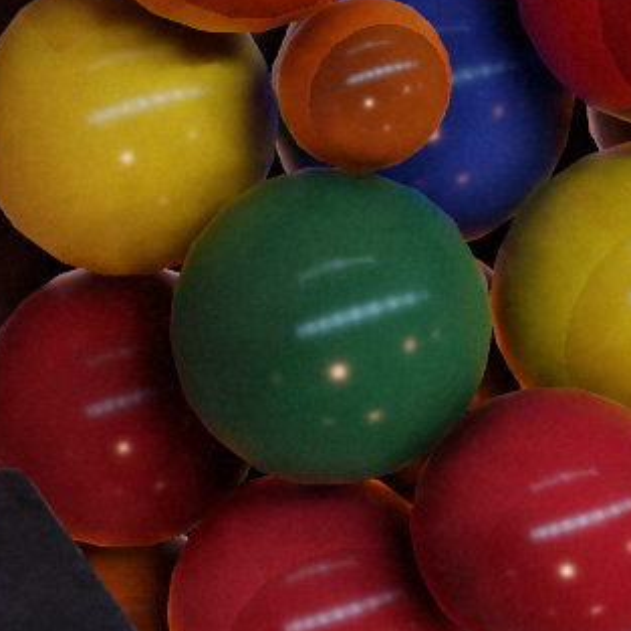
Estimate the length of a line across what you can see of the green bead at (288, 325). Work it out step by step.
Real size ~ 1.7 cm
Edges: (169, 325), (491, 325)
Size in the image = 491 - 169 = 322 px
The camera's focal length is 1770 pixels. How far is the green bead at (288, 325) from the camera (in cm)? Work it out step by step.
Depth = focal length * real size / size in the image = 1770 * 1.7 / 322 = 9.3 cm
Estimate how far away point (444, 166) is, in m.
0.098
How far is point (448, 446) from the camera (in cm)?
9.3
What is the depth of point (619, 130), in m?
0.106
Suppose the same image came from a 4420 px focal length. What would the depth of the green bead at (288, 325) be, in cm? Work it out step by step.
Depth = focal length * real size / size in the image = 4420 * 1.7 / 322 = 23.3 cm
